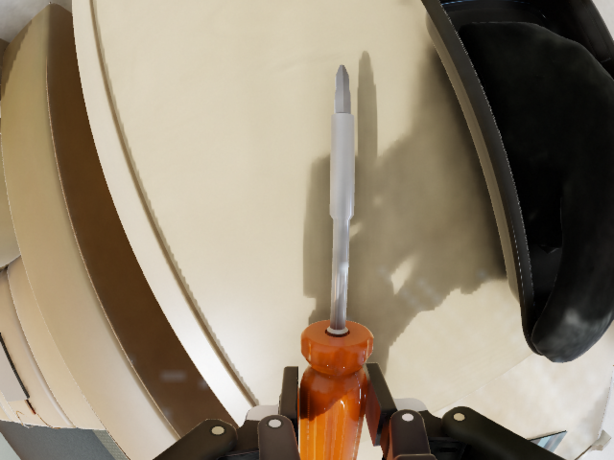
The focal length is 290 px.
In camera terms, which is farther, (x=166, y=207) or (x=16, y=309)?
(x=16, y=309)

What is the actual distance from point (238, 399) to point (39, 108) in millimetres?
306

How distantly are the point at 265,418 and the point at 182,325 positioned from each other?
0.081 metres

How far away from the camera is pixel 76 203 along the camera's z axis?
0.644ft

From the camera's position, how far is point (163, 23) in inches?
5.08

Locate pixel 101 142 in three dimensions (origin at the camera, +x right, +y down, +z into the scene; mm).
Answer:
(-119, -51, 133)

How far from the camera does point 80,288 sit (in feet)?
0.619

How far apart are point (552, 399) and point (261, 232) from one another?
0.333m

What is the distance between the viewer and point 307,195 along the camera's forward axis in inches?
5.45

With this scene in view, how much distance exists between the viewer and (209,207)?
14.0cm

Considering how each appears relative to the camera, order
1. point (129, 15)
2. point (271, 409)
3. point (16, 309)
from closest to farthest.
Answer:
point (271, 409) → point (129, 15) → point (16, 309)

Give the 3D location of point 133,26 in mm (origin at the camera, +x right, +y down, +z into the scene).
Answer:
(-110, -130, 129)

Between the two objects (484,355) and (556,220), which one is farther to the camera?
(484,355)

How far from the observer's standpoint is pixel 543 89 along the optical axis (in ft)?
0.320

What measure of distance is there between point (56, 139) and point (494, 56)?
33.1cm

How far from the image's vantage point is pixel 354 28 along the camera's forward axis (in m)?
0.128

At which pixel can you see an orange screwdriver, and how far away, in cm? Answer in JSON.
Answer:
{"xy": [335, 420], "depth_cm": 10.0}

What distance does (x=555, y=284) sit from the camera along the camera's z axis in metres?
0.093
